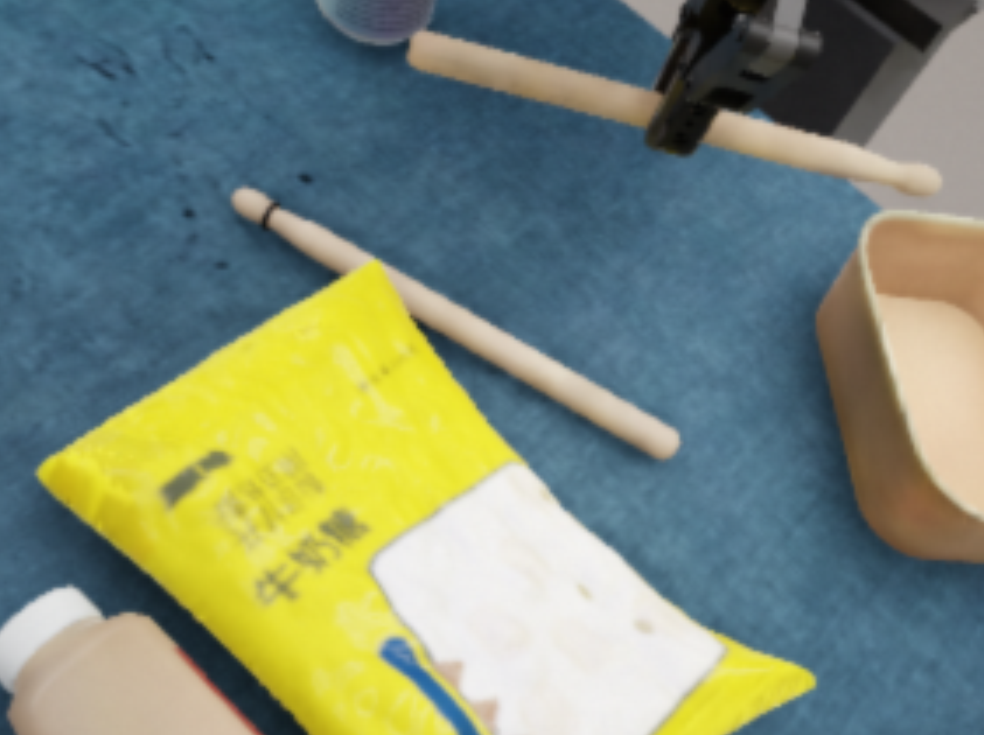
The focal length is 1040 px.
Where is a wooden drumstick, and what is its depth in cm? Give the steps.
Pixel: (492, 64)
Opposite edges: (409, 46), (654, 111)
Apparent size = √((654 − 409)² + (111 − 46)²) = 253 px
Real size ≈ 10.5 cm
Depth = focal length × real size ÷ apparent size = 1040 × 10.5 ÷ 253 = 43.2 cm
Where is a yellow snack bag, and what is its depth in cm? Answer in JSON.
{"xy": [404, 565], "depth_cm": 36.9}
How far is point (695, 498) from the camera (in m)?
0.465
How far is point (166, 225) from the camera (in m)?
0.484
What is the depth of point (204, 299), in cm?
46.8
